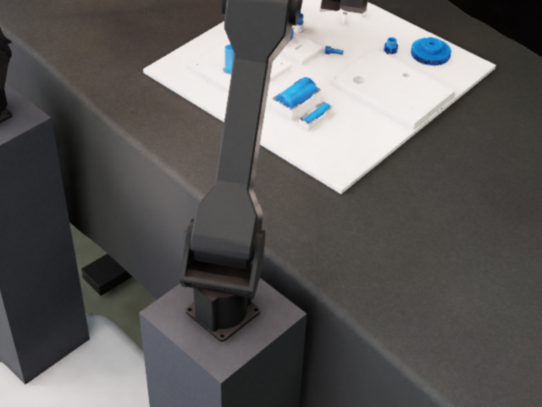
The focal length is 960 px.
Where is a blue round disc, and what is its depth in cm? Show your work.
Position in the image: (429, 55)
Endpoints: (410, 51), (451, 51)
Apparent size = 451 - 410 = 41 px
Real size ≈ 6.3 cm
Distance from the camera = focal length × real size / apparent size = 960 × 6.3 / 41 = 147.5 cm
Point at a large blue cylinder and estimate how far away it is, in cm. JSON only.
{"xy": [293, 92], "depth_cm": 137.4}
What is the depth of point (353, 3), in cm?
140.6
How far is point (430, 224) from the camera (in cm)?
125.3
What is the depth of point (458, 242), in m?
1.232
